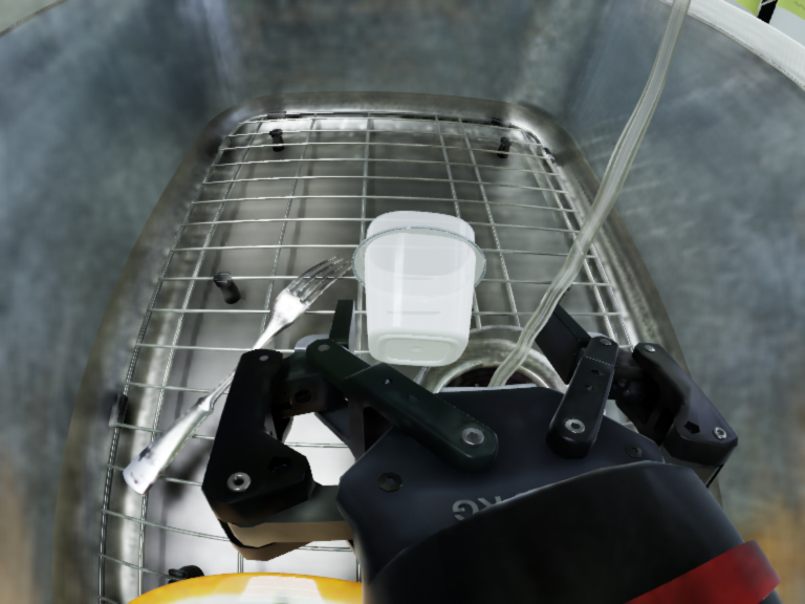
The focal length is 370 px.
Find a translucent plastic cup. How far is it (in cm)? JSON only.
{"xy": [416, 308], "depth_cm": 16.6}
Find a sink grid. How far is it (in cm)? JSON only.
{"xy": [223, 282], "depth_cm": 22.7}
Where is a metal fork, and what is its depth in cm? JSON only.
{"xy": [177, 433], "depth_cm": 16.3}
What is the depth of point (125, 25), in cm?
16.2
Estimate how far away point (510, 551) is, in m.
0.037
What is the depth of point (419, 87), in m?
0.362
